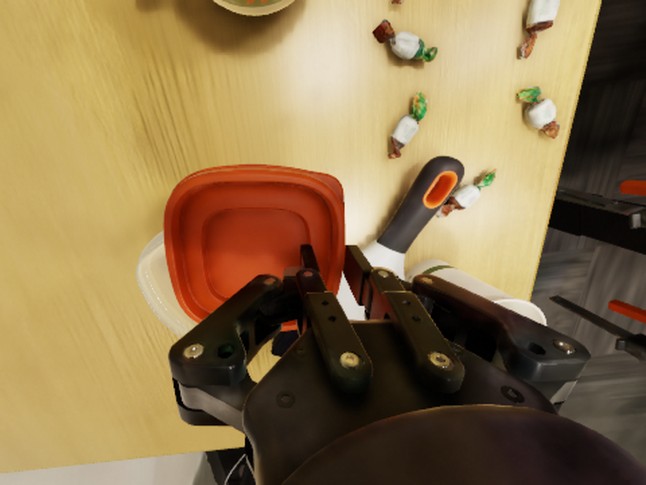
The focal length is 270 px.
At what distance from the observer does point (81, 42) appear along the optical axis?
0.669 feet

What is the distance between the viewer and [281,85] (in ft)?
0.808

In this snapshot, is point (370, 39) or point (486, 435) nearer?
point (486, 435)

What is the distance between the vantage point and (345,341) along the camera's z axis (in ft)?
0.271

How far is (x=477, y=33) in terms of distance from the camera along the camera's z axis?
0.262m

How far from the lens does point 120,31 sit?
0.680 feet

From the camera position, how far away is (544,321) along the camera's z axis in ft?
0.827

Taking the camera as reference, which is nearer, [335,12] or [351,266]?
[351,266]

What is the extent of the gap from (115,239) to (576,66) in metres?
0.494

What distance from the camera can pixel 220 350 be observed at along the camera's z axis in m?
0.080

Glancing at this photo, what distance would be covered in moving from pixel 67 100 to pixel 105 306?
23.0 centimetres

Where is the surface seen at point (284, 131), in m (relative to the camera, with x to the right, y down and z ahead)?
(-0.042, -0.110, 0.261)

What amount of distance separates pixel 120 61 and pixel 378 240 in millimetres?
301

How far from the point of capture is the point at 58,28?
7.77 inches

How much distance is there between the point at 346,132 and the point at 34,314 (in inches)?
17.07

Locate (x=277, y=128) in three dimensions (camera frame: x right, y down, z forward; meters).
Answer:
(-0.049, -0.112, 0.259)

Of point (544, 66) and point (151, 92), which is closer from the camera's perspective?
point (151, 92)

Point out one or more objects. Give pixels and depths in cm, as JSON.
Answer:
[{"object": "sweet", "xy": [408, 42], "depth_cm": 23.8}]
